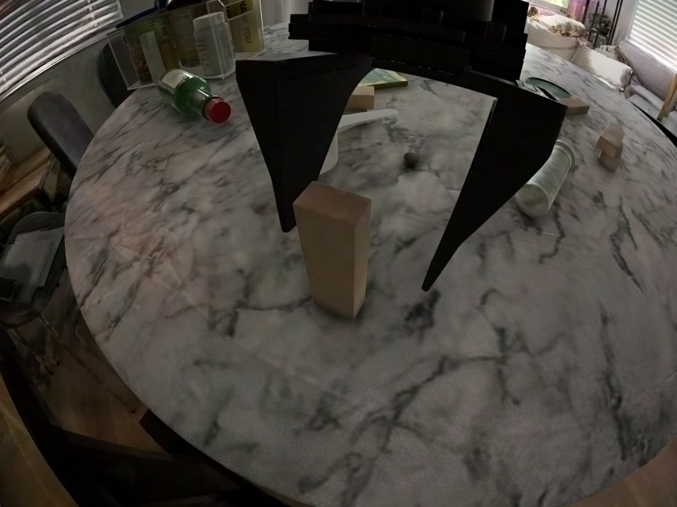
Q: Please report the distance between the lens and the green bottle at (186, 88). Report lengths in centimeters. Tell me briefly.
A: Maybe 28.9 cm.
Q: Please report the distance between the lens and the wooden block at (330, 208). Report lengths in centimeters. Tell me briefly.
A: Maybe 10.8 cm.
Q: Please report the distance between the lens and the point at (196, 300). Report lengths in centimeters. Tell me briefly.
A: Maybe 17.3 cm.
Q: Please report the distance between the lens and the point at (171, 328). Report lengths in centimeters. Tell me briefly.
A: Maybe 16.2 cm.
